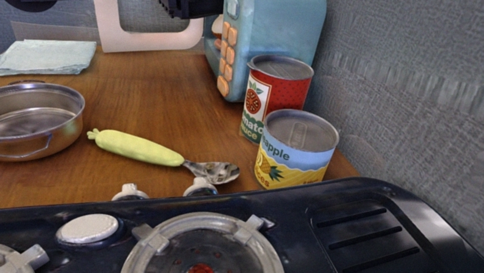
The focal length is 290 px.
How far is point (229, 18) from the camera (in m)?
0.341
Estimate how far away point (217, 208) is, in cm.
18.5
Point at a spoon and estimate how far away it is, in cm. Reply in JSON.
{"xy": [164, 155], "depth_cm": 26.4}
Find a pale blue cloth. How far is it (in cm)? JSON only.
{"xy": [72, 52], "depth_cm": 42.8}
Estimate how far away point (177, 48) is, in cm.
52.8
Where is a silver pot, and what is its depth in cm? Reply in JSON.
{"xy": [49, 124], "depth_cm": 29.5}
